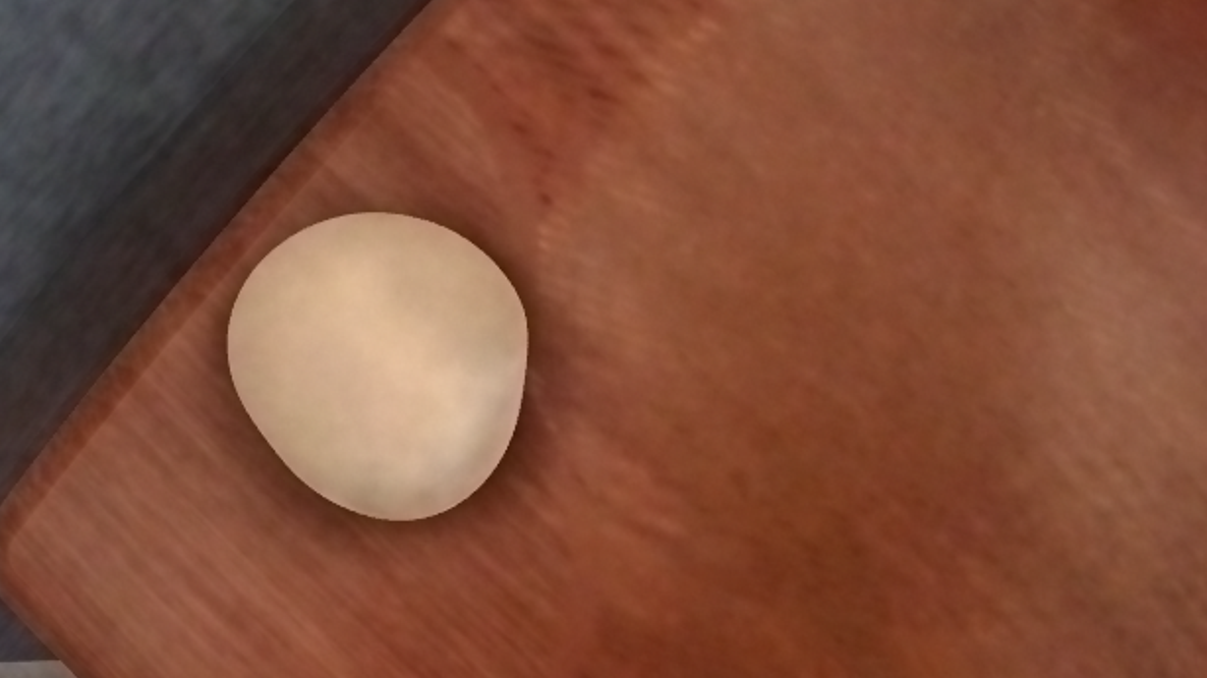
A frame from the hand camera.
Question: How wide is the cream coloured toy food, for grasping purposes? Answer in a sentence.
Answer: It measures about 2.0 in.

